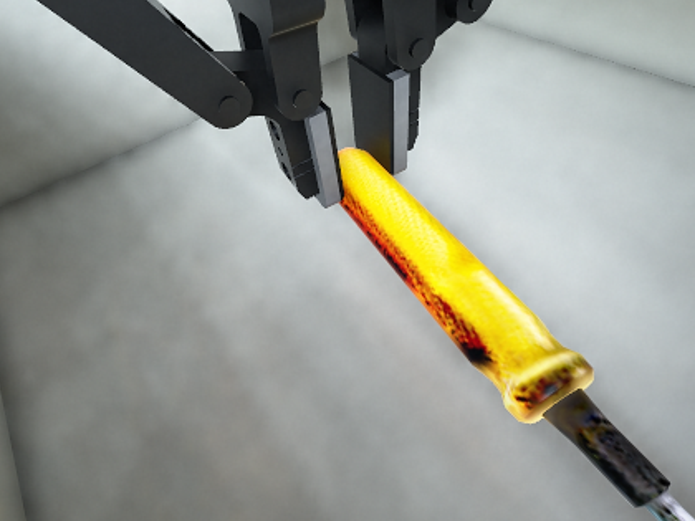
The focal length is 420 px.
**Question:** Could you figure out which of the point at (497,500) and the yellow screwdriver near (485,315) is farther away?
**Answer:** point at (497,500)

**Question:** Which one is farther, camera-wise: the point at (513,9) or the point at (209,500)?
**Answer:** point at (513,9)

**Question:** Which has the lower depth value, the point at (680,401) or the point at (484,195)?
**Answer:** point at (680,401)

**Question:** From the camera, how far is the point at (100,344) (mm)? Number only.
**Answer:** 148

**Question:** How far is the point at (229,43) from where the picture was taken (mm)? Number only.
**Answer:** 222

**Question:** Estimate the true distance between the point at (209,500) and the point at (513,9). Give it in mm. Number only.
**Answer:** 344

